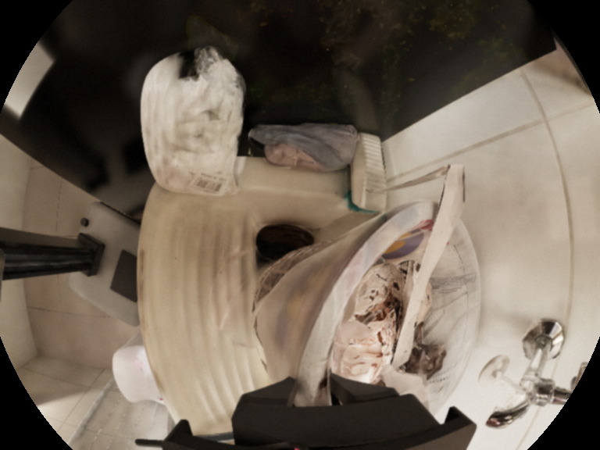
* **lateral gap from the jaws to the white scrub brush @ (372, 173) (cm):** right 10.5
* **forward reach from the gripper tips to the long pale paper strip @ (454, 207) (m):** 0.019
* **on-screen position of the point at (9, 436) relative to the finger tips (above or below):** below
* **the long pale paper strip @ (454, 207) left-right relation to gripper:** right
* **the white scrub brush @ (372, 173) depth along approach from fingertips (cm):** 16.8
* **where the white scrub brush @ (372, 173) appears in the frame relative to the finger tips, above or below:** above
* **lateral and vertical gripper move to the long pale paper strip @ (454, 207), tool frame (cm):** right 13.2 / up 12.9
